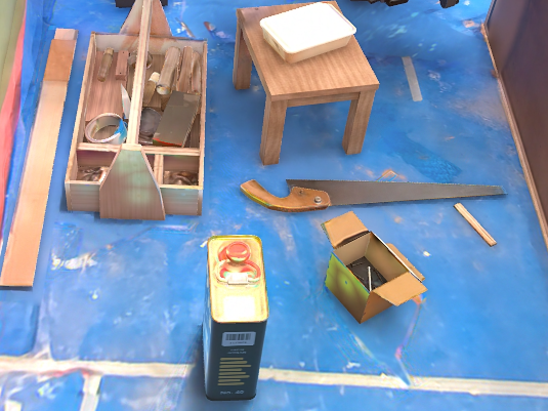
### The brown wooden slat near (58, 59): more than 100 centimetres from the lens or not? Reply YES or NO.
YES

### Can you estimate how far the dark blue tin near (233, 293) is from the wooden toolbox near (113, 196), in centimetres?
44

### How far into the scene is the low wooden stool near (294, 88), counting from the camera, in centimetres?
173

